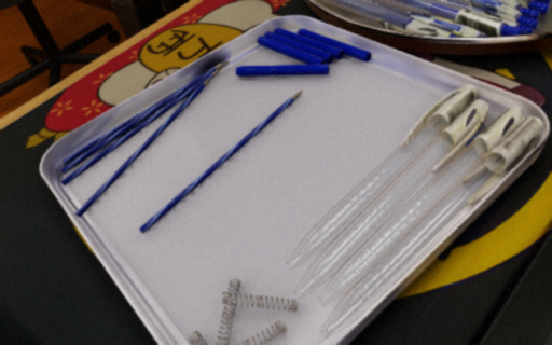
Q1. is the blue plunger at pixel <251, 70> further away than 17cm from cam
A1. Yes.

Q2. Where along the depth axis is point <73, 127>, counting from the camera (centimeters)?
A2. 28.2cm.

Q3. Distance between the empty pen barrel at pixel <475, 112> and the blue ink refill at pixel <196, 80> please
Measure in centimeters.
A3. 15.7cm.

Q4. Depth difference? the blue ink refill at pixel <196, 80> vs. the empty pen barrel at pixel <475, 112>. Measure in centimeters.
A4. 7.0cm.

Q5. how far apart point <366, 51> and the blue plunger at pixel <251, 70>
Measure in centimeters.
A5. 6.7cm.

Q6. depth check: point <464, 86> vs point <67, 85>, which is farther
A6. Point <67, 85>.

